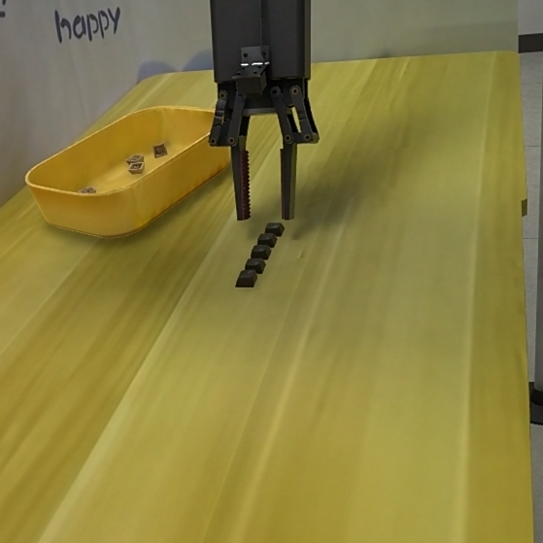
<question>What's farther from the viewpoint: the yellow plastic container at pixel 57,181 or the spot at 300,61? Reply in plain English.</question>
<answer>It would be the yellow plastic container at pixel 57,181.</answer>
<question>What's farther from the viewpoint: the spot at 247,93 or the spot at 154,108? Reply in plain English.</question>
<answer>It would be the spot at 154,108.</answer>
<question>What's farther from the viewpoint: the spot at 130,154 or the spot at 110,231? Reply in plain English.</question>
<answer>It would be the spot at 130,154.</answer>
